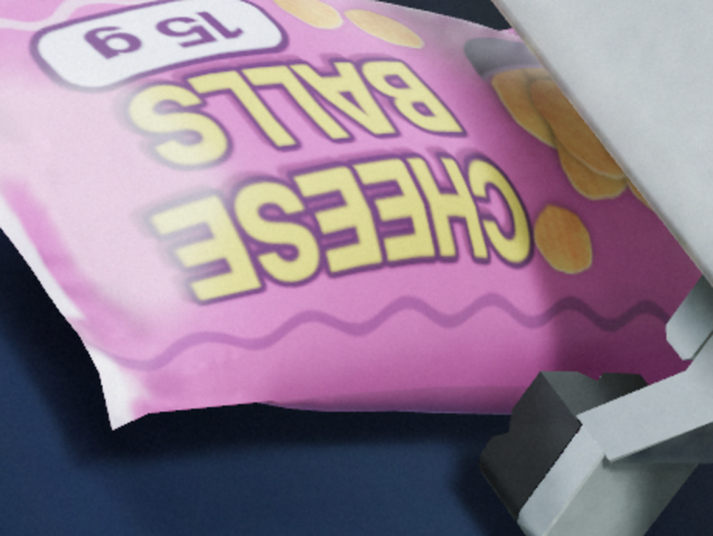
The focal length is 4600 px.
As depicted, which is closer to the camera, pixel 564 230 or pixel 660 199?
pixel 660 199

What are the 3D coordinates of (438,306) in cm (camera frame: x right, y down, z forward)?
(1.0, 0.5, 53.8)

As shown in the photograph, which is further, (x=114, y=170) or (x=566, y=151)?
(x=566, y=151)

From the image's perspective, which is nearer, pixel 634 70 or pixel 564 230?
pixel 634 70

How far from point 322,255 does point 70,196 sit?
30mm

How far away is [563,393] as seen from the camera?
0.541 metres

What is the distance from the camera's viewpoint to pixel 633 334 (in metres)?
0.564

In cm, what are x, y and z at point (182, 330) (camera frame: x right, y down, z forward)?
(-2.0, 0.7, 51.7)

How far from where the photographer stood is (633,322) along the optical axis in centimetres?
56.4

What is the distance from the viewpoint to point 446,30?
58.2 centimetres

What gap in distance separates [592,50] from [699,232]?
2.6 centimetres

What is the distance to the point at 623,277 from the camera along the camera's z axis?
22.20 inches

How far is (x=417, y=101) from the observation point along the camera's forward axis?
1.826ft

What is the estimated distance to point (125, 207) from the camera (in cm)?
52.8

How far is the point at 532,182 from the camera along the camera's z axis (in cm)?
55.9

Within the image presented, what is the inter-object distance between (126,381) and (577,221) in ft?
0.248

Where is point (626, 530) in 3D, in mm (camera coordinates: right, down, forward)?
(32, 31, 550)

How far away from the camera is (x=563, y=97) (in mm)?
573

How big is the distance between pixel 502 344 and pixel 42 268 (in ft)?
0.198

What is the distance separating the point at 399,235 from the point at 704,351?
40 millimetres

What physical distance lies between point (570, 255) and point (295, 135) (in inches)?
1.58
